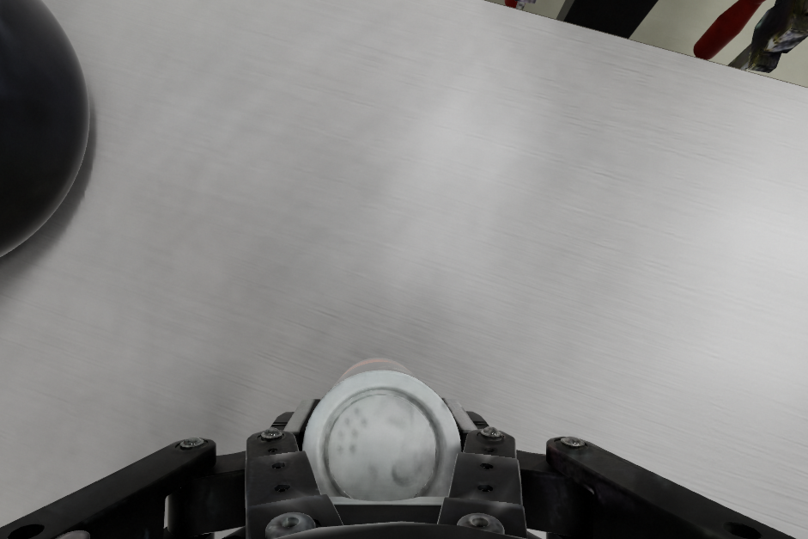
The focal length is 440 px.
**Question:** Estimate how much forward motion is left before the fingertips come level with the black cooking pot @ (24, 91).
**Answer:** Approximately 9.8 cm

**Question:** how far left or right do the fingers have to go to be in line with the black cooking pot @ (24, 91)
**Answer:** 20.4 cm to the left

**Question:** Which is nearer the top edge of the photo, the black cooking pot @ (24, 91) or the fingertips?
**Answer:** The black cooking pot @ (24, 91)

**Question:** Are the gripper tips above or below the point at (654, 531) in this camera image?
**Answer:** Above

